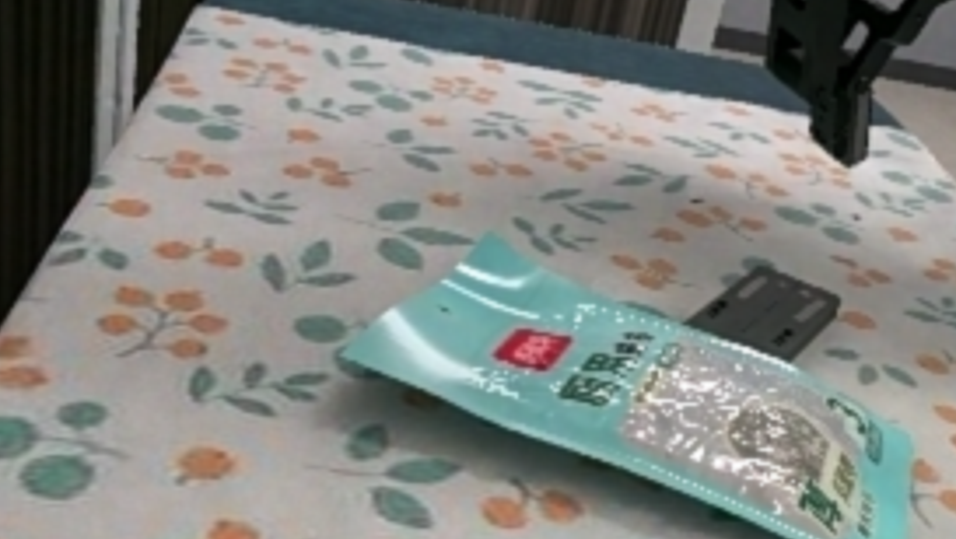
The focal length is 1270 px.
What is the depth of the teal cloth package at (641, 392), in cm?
66.0
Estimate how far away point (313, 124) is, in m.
0.964
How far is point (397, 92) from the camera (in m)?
1.070
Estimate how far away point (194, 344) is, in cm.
65.0
